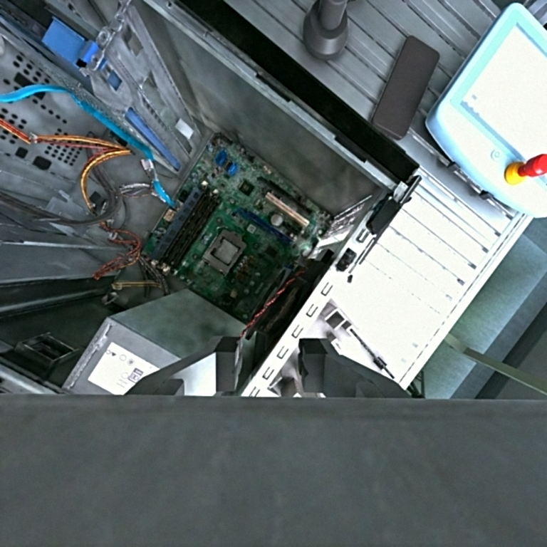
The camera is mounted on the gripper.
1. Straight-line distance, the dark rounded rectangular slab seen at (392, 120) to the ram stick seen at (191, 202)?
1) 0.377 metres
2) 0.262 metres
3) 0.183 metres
1) 0.377 metres
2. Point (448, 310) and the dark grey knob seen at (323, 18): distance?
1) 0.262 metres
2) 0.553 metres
2) 0.553 metres
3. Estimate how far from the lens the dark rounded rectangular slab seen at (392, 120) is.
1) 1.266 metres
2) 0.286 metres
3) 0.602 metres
2) 0.286 metres
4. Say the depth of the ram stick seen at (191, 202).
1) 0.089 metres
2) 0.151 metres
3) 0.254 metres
3) 0.254 metres
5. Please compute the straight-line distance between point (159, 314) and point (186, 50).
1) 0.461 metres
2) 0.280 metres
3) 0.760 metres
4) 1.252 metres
2) 0.280 metres
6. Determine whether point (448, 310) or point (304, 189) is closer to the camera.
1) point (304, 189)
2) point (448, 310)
1) point (304, 189)
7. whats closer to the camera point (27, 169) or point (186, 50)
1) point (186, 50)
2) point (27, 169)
1) point (186, 50)
